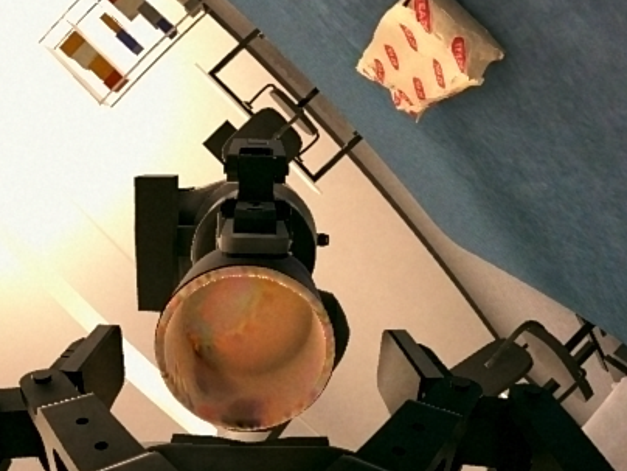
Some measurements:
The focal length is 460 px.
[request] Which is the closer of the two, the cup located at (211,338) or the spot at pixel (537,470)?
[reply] spot at pixel (537,470)
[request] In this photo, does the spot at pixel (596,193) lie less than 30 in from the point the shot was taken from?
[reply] yes
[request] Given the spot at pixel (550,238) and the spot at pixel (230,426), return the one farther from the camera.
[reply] spot at pixel (550,238)
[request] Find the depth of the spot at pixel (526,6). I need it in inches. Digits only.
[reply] 7.8
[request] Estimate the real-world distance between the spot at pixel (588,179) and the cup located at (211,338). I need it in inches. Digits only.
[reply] 10.2
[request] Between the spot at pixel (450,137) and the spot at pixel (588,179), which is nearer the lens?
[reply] spot at pixel (588,179)
